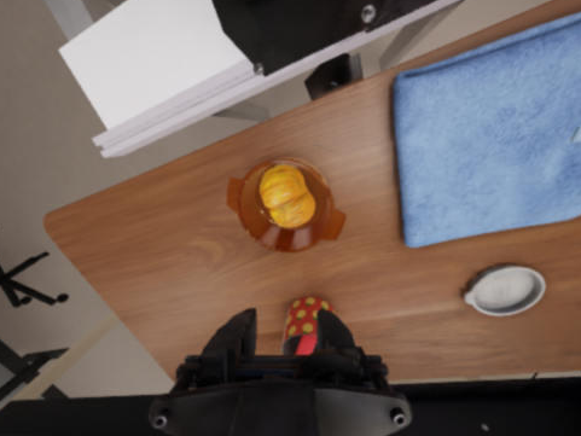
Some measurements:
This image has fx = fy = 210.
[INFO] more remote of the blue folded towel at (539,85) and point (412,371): point (412,371)
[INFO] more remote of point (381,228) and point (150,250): point (150,250)
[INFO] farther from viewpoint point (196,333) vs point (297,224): point (196,333)
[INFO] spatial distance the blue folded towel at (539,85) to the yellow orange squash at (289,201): 195 millimetres
